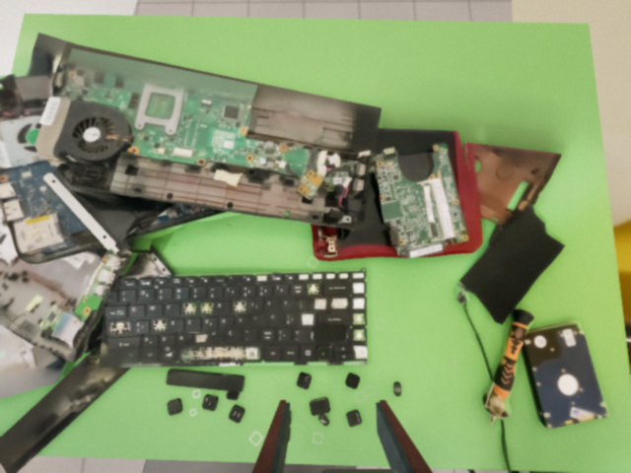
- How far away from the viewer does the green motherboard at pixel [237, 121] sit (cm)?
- About 24.5 cm
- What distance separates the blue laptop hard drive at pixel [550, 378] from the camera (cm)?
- About 25.3 cm
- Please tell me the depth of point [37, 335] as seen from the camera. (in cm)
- About 24.5 cm
